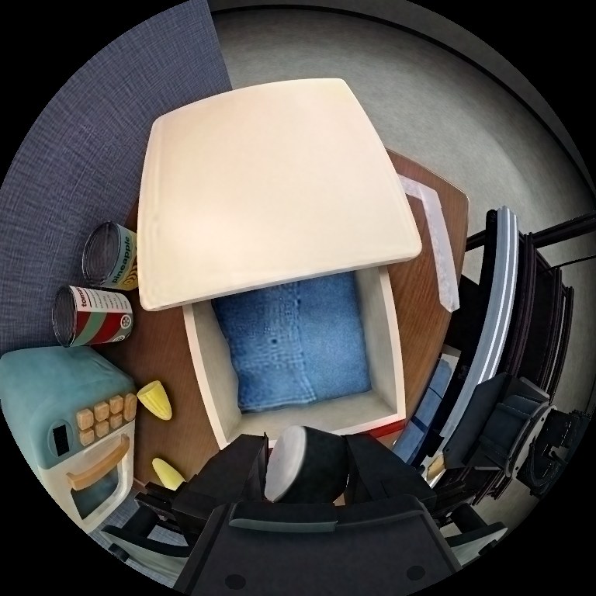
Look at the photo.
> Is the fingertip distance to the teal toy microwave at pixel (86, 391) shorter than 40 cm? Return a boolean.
true
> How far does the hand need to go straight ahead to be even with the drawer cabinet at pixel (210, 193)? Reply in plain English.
It's 1.1 cm.
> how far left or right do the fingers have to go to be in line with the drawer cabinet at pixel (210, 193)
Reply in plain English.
Something like 4.7 cm to the left.
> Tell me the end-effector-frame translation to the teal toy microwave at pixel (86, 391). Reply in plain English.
It's 18.0 cm to the left, 1.1 cm down and 3.2 cm forward.
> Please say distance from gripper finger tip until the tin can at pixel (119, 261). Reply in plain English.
20.3 cm, roughly.
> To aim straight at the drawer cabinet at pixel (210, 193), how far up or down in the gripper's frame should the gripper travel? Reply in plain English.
Roughly 11.9 cm up.
